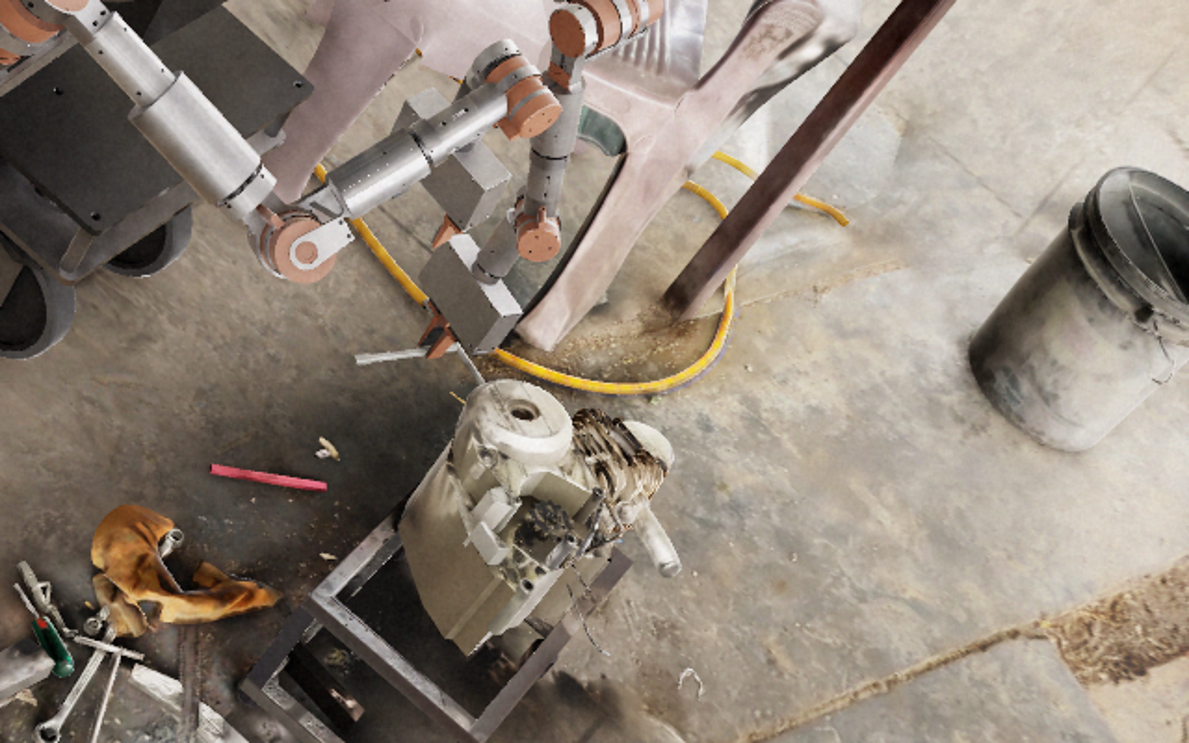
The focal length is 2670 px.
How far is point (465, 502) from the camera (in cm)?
307.0
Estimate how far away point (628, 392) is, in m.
3.94
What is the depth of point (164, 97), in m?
2.70
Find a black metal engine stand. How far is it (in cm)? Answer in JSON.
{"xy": [372, 649], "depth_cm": 305.2}
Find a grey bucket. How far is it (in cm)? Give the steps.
Position in the image: (1121, 266)
Endpoints: (1036, 258), (1179, 368)
Size in the image = sqrt((1179 - 1036)**2 + (368 - 258)**2) = 180 px
Real size ~ 29.0 cm
Distance from the camera = focal length * real size / size in the image = 2670 * 29.0 / 180 = 430.2 cm
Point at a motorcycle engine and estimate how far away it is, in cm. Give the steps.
Position in the image: (517, 539)
Endpoints: (401, 519), (653, 516)
Size in the image = sqrt((653 - 401)**2 + (519 - 516)**2) = 252 px
Real size ~ 31.7 cm
Distance from the camera = focal length * real size / size in the image = 2670 * 31.7 / 252 = 335.9 cm
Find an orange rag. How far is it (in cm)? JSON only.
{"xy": [136, 599], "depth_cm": 323.3}
